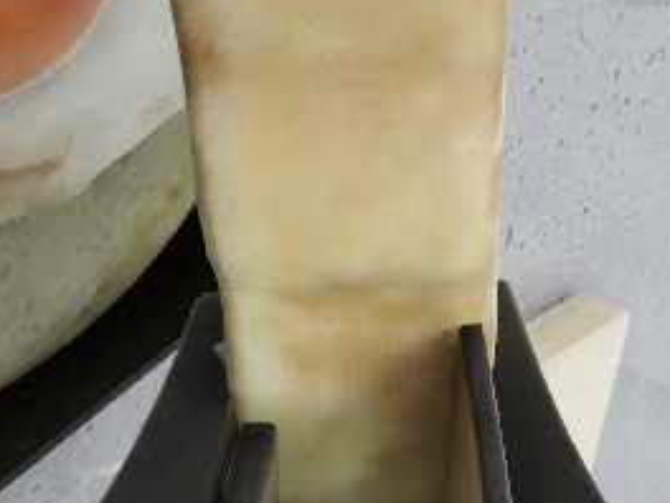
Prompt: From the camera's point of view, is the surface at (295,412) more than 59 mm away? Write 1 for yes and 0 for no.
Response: 1

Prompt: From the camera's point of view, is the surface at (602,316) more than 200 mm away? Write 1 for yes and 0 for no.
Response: 1

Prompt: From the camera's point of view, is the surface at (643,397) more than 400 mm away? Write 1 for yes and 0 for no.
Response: 1

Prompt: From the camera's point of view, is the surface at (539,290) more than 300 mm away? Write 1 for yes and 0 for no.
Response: 1

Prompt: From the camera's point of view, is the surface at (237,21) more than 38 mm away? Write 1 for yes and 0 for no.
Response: 1

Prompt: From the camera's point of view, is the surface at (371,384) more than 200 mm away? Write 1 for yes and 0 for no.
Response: 0

